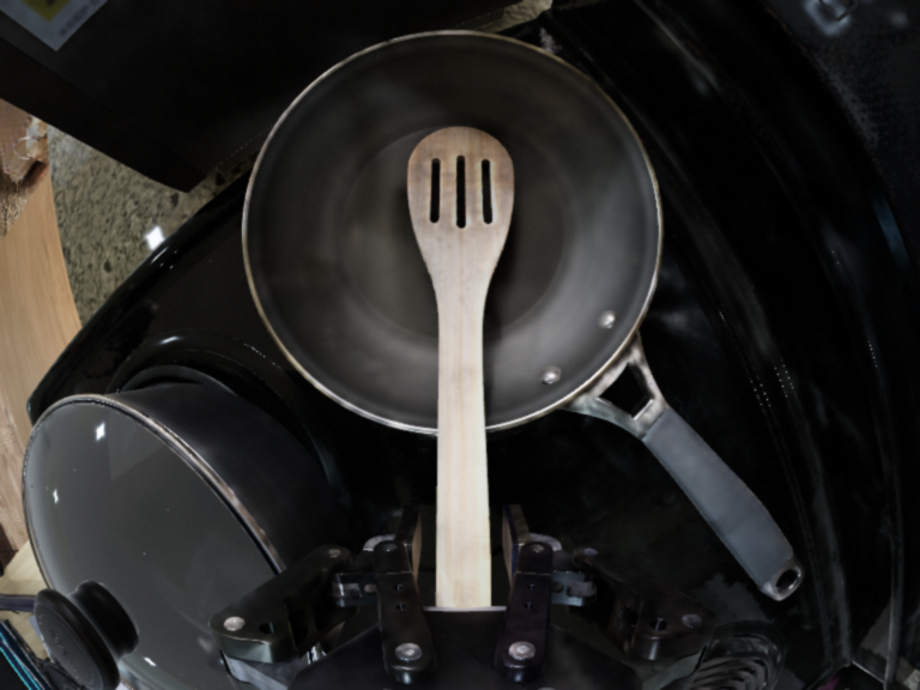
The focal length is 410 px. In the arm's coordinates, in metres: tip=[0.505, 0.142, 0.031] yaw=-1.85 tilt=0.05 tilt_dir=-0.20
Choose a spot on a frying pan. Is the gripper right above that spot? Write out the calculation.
Frying pan: pixel (351, 234)
Where the gripper would land: (462, 479)
Gap right in the picture ≈ -0.063 m
Gap up in the picture ≈ 0.143 m
Picture right, in the arm's axes = (cos(yaw), sin(yaw)) = (cos(-1.85), sin(-1.85)) = (-0.276, -0.961)
Picture up, in the arm's axes = (-sin(yaw), cos(yaw)) = (0.961, -0.276)
Move = gap right · picture right + gap up · picture up = -0.063 · (-0.276, -0.961) + 0.143 · (0.961, -0.276) = (0.155, 0.021) m
New position = tip + move = (0.505, 0.142) + (0.155, 0.021) = (0.660, 0.163) m
Length of the move = √(0.155² + 0.021²) = 0.156 m
Lined up (within 0.02 m)? 0.156 ≥ 0.02, so no
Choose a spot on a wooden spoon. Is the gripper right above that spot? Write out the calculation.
Wooden spoon: pixel (478, 255)
Where the gripper would land: (462, 479)
Gap right in the picture ≈ 0.007 m
Gap up in the picture ≈ 0.126 m
Picture right, in the arm's axes = (cos(yaw), sin(yaw)) = (cos(-1.85), sin(-1.85)) = (-0.276, -0.961)
Picture up, in the arm's axes = (-sin(yaw), cos(yaw)) = (0.961, -0.276)
Move = gap right · picture right + gap up · picture up = 0.007 · (-0.276, -0.961) + 0.126 · (0.961, -0.276) = (0.119, -0.042) m
New position = tip + move = (0.505, 0.142) + (0.119, -0.042) = (0.624, 0.100) m
Length of the move = √(0.119² + (-0.042)²) = 0.126 m
Lined up (within 0.02 m)? 0.126 ≥ 0.02, so no
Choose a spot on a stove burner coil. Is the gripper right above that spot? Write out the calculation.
Stove burner coil: pixel (768, 660)
Where the gripper would land: (462, 479)
Gap right in the picture ≈ 0.285 m
Gap up in the picture ≈ -0.210 m
Picture right, in the arm's axes = (cos(yaw), sin(yaw)) = (cos(-1.85), sin(-1.85)) = (-0.276, -0.961)
Picture up, in the arm's axes = (-sin(yaw), cos(yaw)) = (0.961, -0.276)
Move = gap right · picture right + gap up · picture up = 0.285 · (-0.276, -0.961) + (-0.210) · (0.961, -0.276) = (-0.280, -0.216) m
New position = tip + move = (0.505, 0.142) + (-0.280, -0.216) = (0.225, -0.074) m
Length of the move = √((-0.280)² + (-0.216)²) = 0.354 m
Lined up (within 0.02 m)? 0.354 ≥ 0.02, so no
